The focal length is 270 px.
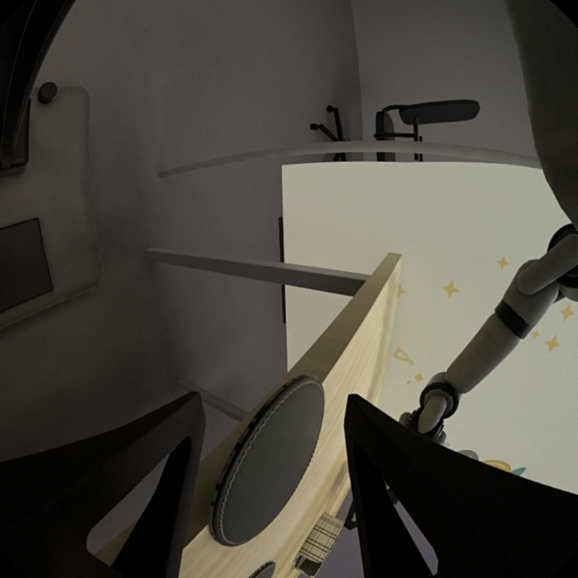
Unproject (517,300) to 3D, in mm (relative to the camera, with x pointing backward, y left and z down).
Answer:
(-257, -293, 15)

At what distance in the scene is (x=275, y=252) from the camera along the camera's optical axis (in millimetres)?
1455

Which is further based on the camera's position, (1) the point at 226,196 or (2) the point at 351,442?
(1) the point at 226,196

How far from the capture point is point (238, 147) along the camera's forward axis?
1.046 metres

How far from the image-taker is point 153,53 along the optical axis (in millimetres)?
570

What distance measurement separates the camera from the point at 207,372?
3.668 feet

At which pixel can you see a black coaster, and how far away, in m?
(232,515), 0.082 m

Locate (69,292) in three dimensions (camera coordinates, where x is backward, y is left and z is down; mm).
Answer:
(-433, 461, 7)

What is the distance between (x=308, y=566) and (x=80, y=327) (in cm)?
79.3

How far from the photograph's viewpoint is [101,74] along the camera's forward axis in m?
0.463

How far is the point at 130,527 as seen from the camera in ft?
0.215

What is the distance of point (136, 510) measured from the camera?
0.760 m

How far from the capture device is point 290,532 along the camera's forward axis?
18.3 centimetres

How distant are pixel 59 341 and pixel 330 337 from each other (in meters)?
0.759

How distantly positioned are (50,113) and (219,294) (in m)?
0.922

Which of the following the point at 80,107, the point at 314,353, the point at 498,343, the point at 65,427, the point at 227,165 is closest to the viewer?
the point at 314,353

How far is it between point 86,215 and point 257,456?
0.581 m

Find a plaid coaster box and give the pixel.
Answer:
[322, 533]

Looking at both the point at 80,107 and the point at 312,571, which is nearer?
the point at 312,571
